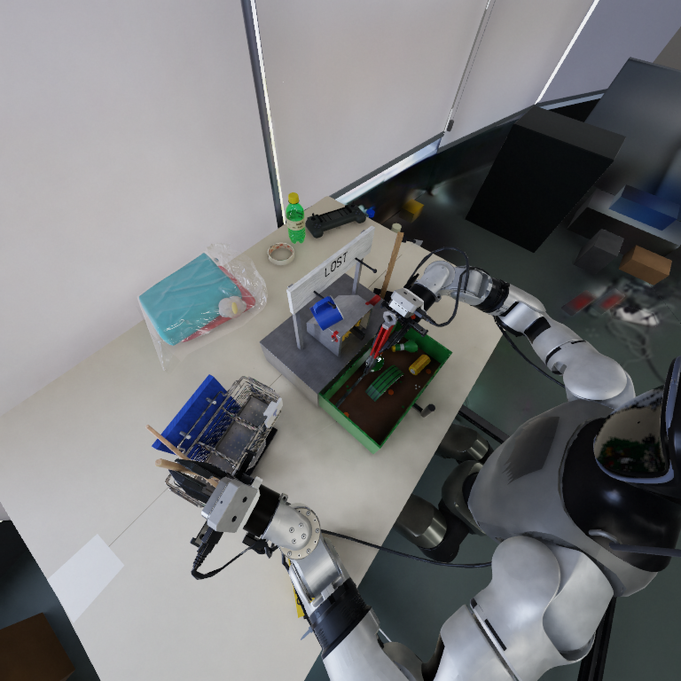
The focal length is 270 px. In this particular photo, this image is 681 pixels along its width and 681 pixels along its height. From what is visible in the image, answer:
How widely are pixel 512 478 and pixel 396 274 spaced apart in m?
0.66

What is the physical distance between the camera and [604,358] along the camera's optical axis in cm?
39.6

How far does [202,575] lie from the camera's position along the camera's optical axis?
285mm

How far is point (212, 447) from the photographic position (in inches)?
20.80

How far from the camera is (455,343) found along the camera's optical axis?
76.9 cm

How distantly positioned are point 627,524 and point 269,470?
1.792ft

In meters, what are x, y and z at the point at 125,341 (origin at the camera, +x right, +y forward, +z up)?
(-0.562, 0.713, -0.003)

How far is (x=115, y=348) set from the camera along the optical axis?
70.1 centimetres

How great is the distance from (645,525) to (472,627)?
19.9 centimetres

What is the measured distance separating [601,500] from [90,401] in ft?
3.03

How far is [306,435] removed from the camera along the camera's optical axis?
622 mm

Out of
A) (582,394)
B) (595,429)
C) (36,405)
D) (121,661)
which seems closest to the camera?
(595,429)

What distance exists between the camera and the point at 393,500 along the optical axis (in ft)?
1.86

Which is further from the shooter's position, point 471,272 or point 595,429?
point 471,272

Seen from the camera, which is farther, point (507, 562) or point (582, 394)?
point (582, 394)

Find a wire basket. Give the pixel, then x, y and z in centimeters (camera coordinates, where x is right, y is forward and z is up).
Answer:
[236,439], at (-21.8, 56.9, -20.7)

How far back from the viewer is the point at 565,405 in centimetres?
39.3

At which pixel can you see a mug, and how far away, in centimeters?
[323, 309], 49.1 centimeters

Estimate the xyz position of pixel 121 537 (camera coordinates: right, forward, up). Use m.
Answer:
(-0.410, 0.512, -0.370)

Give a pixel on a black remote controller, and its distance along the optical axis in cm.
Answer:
(317, 228), 93.0 cm
